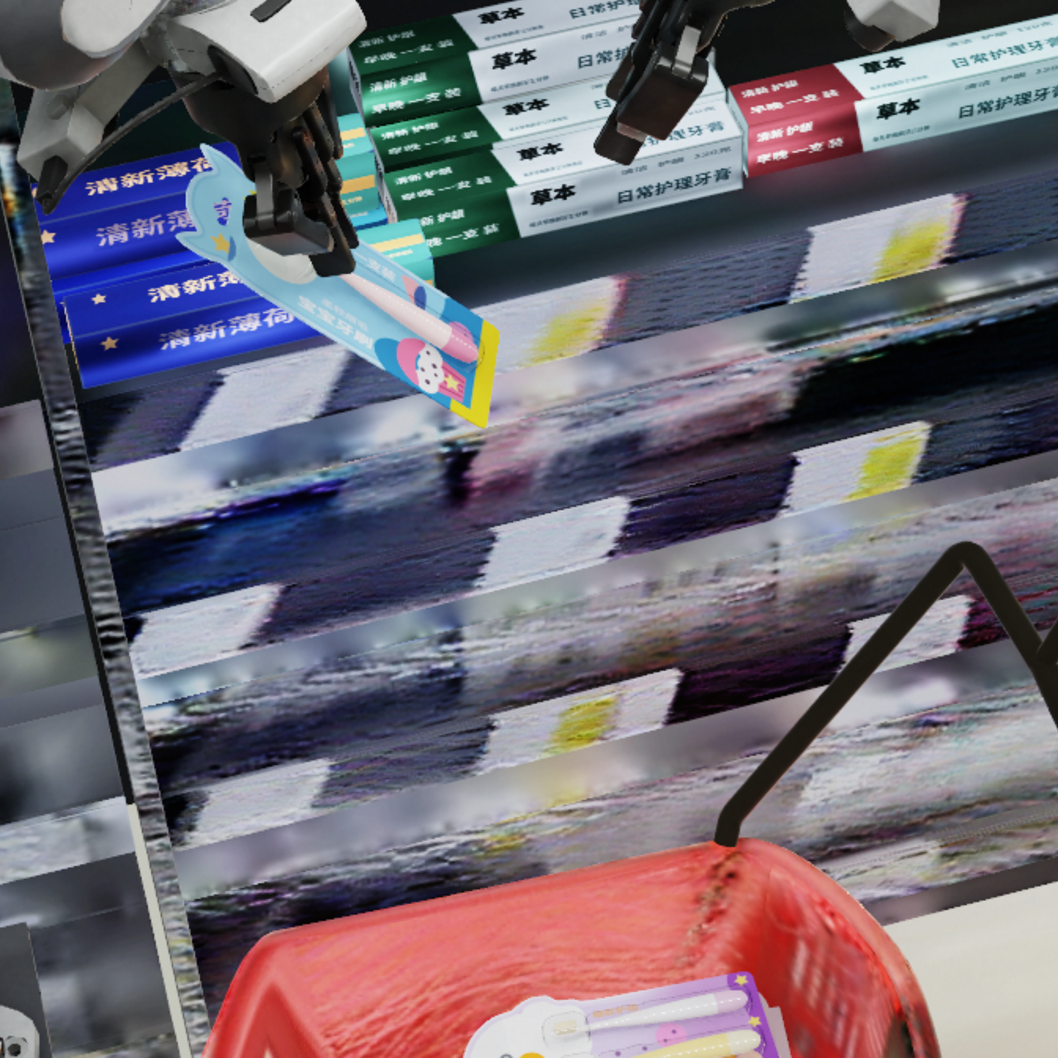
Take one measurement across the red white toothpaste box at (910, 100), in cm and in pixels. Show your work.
Physical size ~ 6.1 cm
Endpoints: (899, 48), (919, 140)
Apparent size = sqrt((919 - 899)**2 + (140 - 48)**2) = 94 px
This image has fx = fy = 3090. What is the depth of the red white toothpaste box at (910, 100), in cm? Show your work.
Distance = focal length * physical size / apparent size = 3090 * 6.1 / 94 = 200.5 cm
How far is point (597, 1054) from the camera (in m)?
2.161
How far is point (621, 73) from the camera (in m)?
1.654
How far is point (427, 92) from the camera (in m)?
2.012
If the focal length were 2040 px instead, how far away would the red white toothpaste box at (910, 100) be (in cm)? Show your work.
Distance = focal length * physical size / apparent size = 2040 * 6.1 / 94 = 132.4 cm
